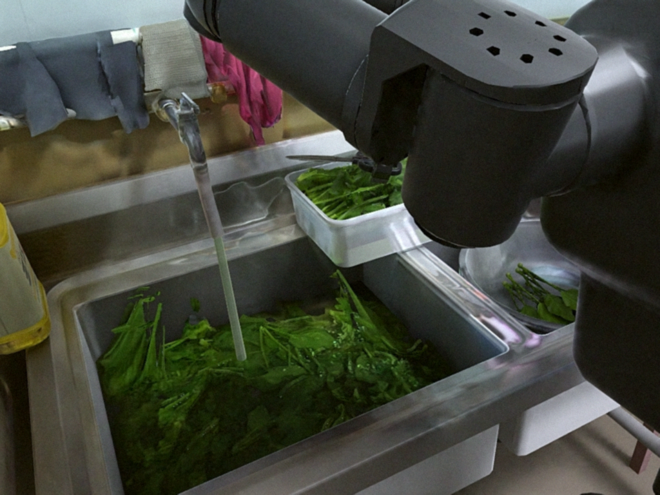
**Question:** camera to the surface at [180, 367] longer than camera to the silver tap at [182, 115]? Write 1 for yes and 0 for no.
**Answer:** 1

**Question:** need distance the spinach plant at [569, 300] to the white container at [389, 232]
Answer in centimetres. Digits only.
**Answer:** 43.2

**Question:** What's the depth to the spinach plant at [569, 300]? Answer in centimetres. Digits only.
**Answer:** 112.9

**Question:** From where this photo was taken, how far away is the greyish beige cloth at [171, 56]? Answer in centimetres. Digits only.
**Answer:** 85.3

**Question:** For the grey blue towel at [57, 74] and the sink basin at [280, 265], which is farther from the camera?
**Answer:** sink basin

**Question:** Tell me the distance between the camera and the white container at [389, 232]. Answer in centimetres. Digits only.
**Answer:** 94.2

